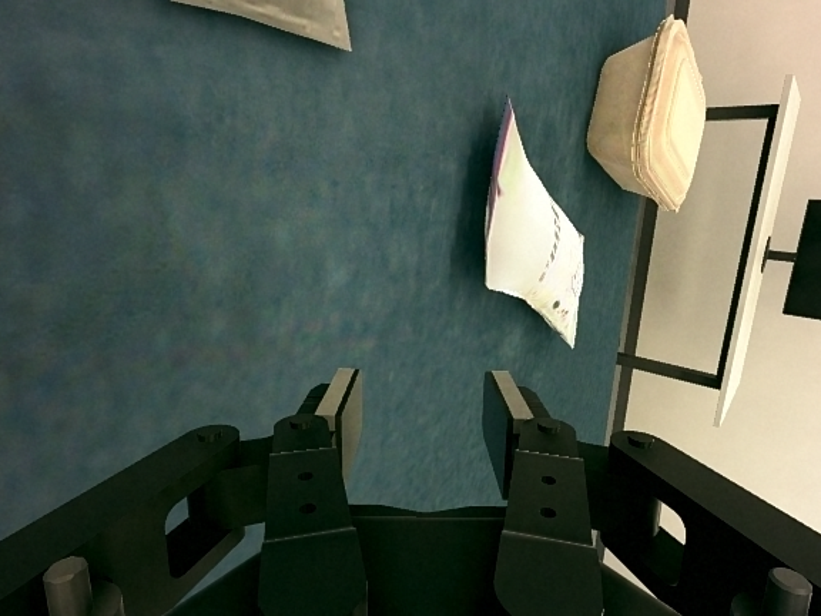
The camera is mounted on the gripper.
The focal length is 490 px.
Robot self-check: advance 54cm in gripper direction; still short of the beige lidded food box near (x=663, y=163)? Write 1 for yes and 0 for no. 0
Distance the end effector must still advance to draw level with the small white packet near (x=523, y=228) in cm? Just the number. 18.7
how far left or right do the fingers have to go to be in line with the small white packet near (x=523, y=228)
Answer in cm. 6.8 right
Lateral offset direction of pixel (x=452, y=417) relative to the TCP: left or right? right
vertical offset of the small white packet near (x=523, y=228) from the tool axis in the end effector's frame in cm? 4.3 up
how far to strafe and how far to raise or lower to aim at the beige lidded food box near (x=663, y=163)
Answer in cm. 21.5 right, 9.3 up
What's the left-right separation from the fingertips to pixel (x=81, y=298) in cm? 11.1 left
Does the end effector have to travel left to line up with pixel (x=369, y=211)? Write 1 for yes and 0 for no. 1
